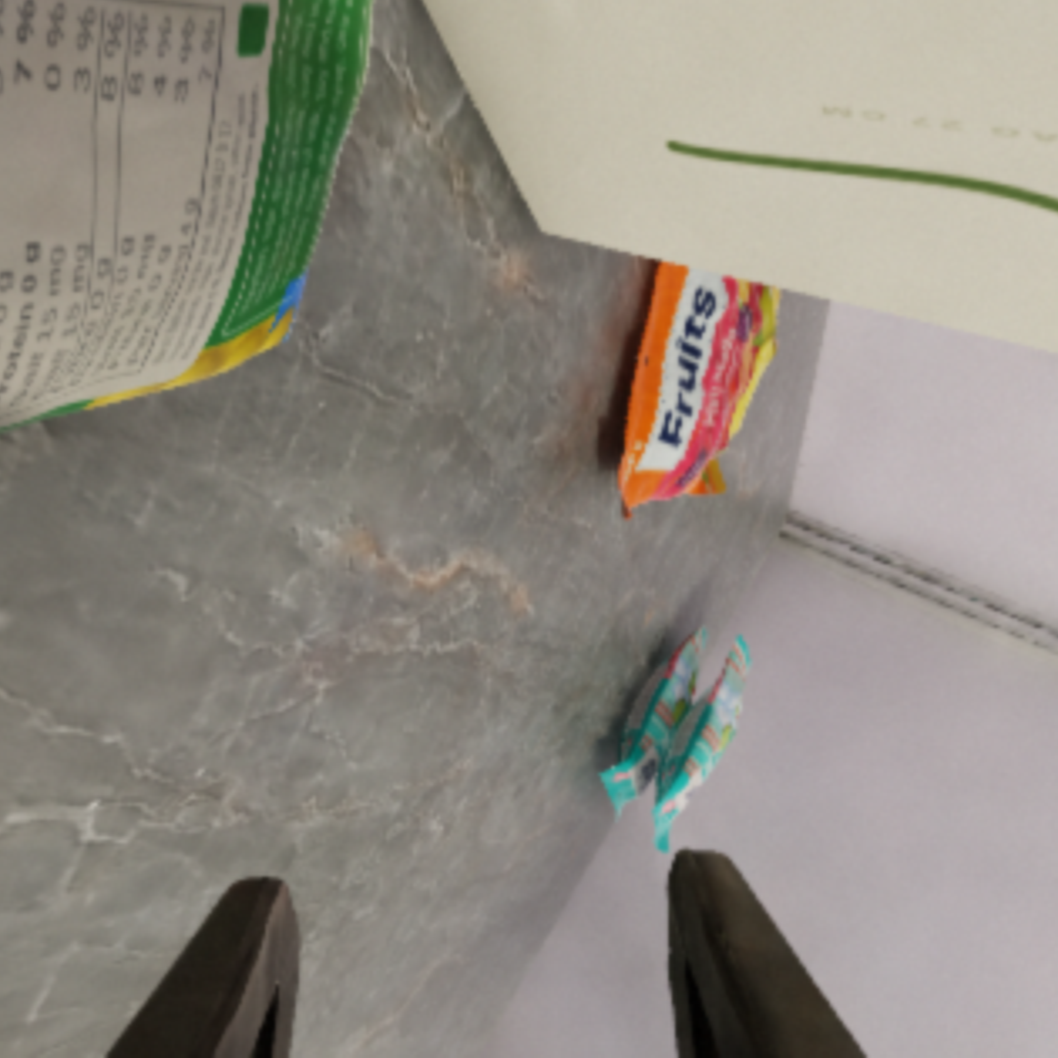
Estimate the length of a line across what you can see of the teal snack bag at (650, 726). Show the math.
True span ≈ 15.7 cm
Opposite edges: (611, 802), (704, 624)
Apparent span = √((704 − 611)² + (802 − 624)²) = 201 px
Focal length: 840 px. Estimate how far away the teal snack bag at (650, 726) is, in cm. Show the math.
Distance = focal length × true span / apparent span = 840 × 15.7 / 201 = 65.6 cm
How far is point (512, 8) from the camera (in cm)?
17.7
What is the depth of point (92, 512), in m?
0.175
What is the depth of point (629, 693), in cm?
65.9
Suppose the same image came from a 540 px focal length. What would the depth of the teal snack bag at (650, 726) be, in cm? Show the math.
Distance = focal length × true span / apparent span = 540 × 15.7 / 201 = 42.2 cm
